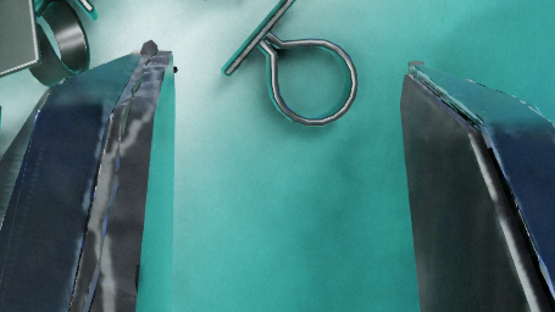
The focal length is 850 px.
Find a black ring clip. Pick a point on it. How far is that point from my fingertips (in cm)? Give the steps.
Where the fingertips would meet: at (282, 72), depth ~ 10.5 cm
Black ring clip: at (259, 34), depth ~ 11.7 cm
Ahead = object depth - fingertip depth = 11.7 - 10.5 = 1.2 cm
Right of the fingertips ~ -0.2 cm
Down from the fingertips ~ -0.5 cm
Distance = sqrt(ahead**2 + right**2 + down**2) = sqrt(1.2**2 + (-0.2)**2 + (-0.5)**2) = 1.3 cm
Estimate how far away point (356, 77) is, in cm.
11.9
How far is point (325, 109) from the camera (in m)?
0.124
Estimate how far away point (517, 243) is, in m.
0.062
